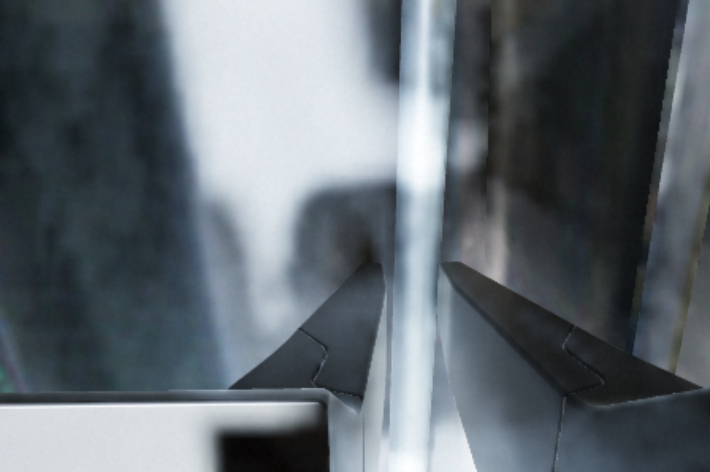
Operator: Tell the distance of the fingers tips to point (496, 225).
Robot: Looks like 2 centimetres.
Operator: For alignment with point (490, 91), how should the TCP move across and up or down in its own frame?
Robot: It's 1 centimetre right and 4 centimetres up.
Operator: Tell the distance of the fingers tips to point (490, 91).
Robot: Looks like 4 centimetres.
